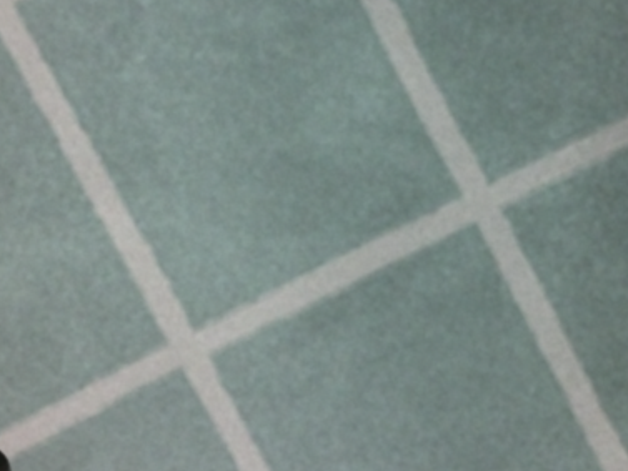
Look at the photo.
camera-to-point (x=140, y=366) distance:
0.175 m
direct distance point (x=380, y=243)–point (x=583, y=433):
0.034 m
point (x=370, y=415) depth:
0.174 m
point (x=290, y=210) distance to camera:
0.170 m
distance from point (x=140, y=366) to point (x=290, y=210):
0.027 m
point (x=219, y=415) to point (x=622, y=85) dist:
0.063 m
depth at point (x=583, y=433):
0.172 m
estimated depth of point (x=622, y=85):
0.163 m
